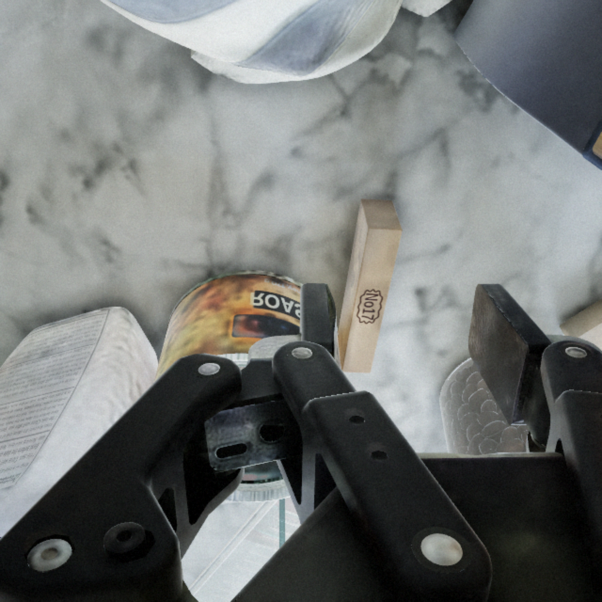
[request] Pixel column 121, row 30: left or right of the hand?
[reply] Left.
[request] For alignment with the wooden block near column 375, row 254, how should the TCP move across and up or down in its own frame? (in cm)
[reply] 0.4 centimetres to the right, then 1.1 centimetres down.
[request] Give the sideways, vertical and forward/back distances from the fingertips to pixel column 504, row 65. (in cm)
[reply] 2.8 centimetres to the right, then 6.3 centimetres up, then 2.3 centimetres forward.
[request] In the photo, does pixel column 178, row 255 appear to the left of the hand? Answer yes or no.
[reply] Yes.
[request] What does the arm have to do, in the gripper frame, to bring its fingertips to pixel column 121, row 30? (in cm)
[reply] 9.1 centimetres to the left, then 7.2 centimetres up, then 8.9 centimetres forward.
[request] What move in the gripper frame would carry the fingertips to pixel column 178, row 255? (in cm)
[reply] 8.1 centimetres to the left, then 2.1 centimetres down, then 10.5 centimetres forward.
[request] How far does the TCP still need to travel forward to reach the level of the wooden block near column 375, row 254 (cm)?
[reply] Roughly 7.7 centimetres.
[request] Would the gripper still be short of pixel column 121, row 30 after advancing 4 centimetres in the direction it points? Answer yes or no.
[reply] Yes.
